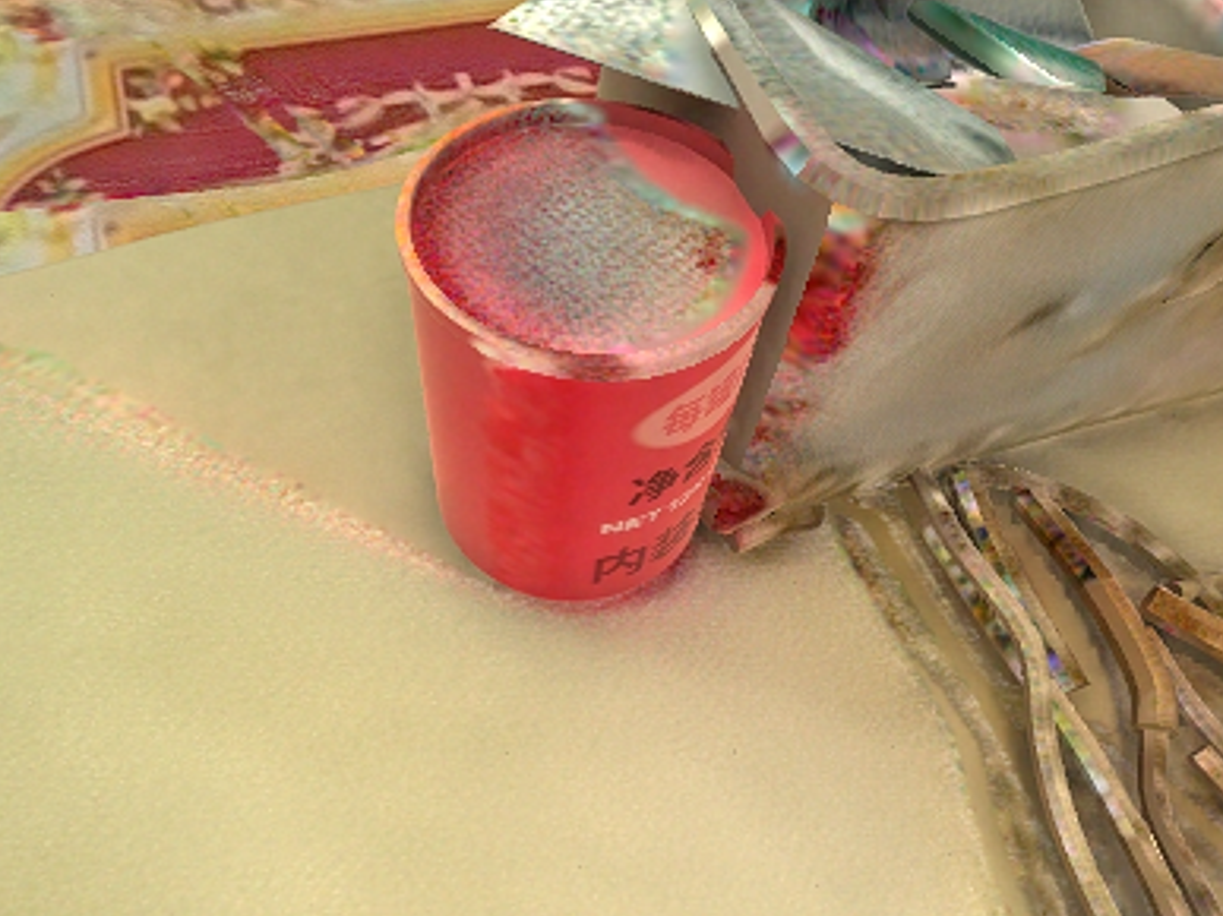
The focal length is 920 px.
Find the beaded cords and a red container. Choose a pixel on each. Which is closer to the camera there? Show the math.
Beaded cords: at (1158, 693), depth ~ 21.0 cm
Red container: at (526, 213), depth ~ 17.1 cm
Depths: 17.1 < 21.0
Answer: red container
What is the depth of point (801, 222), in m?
0.16
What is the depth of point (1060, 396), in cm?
23.1
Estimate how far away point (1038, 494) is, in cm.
24.1
